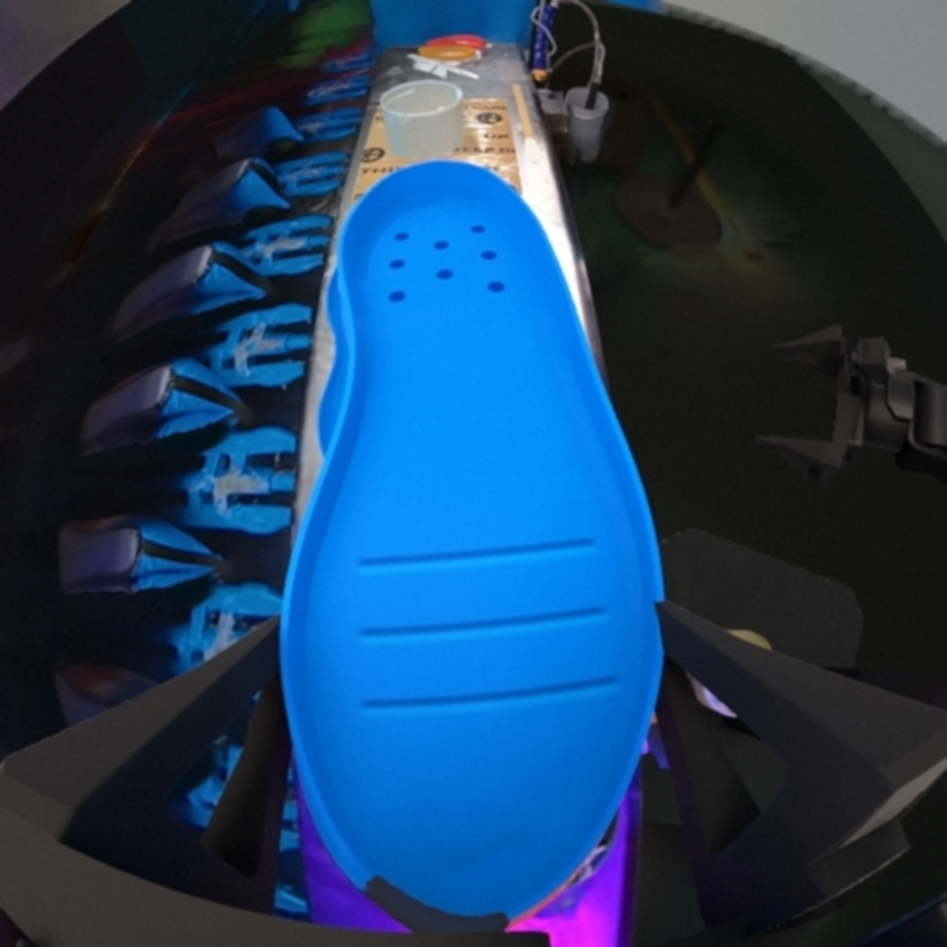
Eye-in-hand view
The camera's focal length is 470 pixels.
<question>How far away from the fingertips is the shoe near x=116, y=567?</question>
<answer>32.0 cm.</answer>
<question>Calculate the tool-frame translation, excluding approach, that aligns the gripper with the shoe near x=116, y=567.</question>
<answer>Left: 26.3 cm, down: 10.2 cm.</answer>
